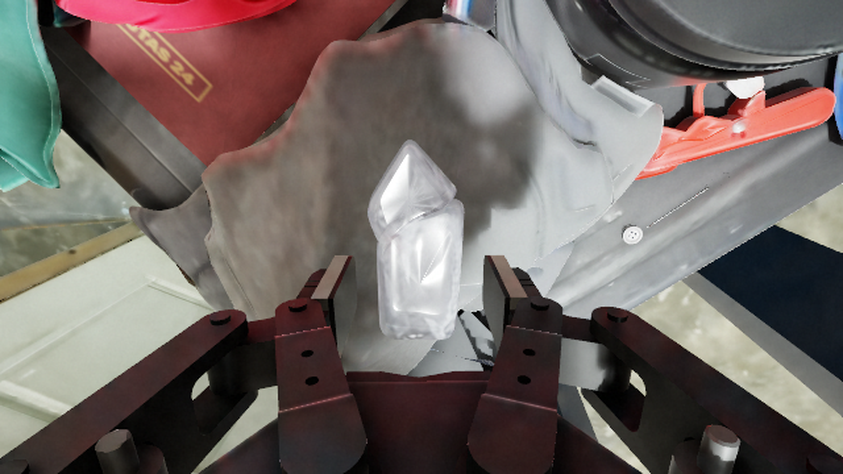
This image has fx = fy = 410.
**Question:** Figure out the distance from the fingertips to the surface at column 364, row 257.
**Answer:** Around 1.6 in.

**Question:** Aligning with the small translucent bottle near column 415, row 306. Lateral correction? Vertical correction?
**Answer:** Left 0.1 in / down 0.7 in.

**Question:** How far must you still advance to be level with the red toy pistol near column 713, row 137?
**Answer:** Around 3.1 in.

**Question:** From what the wrist cam shows, up or down to be dead-on the red toy pistol near column 713, row 137?
**Answer:** Up.

**Question:** Gripper needs to face the surface at column 556, row 26. What's the shift across and up/down?
**Answer:** Right 2.3 in / up 3.7 in.

**Question:** How far to the left or right of where the gripper is pointing is the red toy pistol near column 713, row 137?
**Answer:** Right 6.0 in.

**Question:** How far must the jaws travel forward to reach the level of the small translucent bottle near column 415, row 306?
**Answer:** Around 0.7 in.

